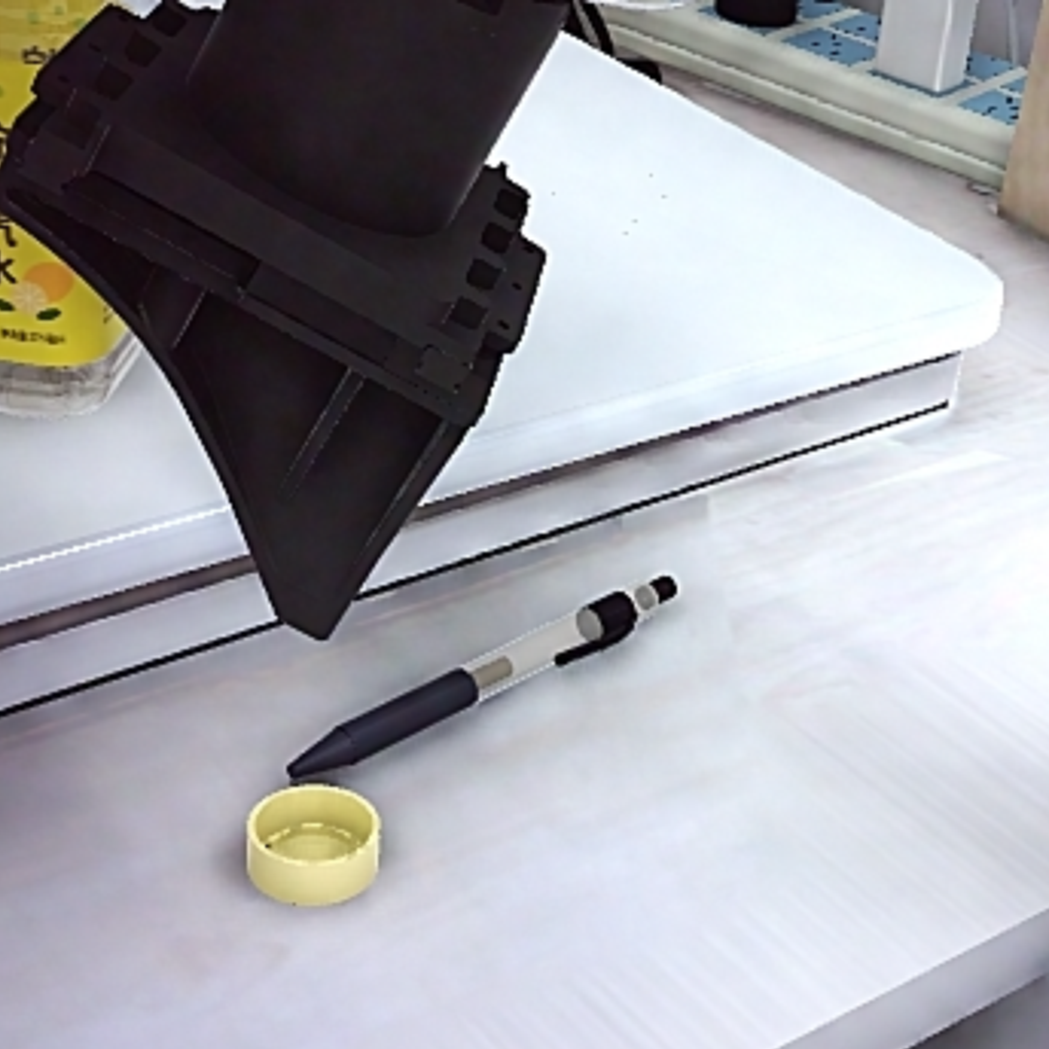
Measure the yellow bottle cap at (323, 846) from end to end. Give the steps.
Actual size ≈ 3.0 cm
Edges: (247, 846), (378, 846)
Size in the image = 378 − 247 = 131 px
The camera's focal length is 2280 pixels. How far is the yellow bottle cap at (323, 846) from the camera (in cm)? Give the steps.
Distance from the camera = focal length × actual size / size in the image = 2280 × 3.0 / 131 = 52.2 cm
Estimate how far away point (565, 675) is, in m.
0.638
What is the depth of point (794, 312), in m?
0.739
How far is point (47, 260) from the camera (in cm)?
58.1
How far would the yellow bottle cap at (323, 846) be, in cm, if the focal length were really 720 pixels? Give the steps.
Distance from the camera = focal length × actual size / size in the image = 720 × 3.0 / 131 = 16.5 cm
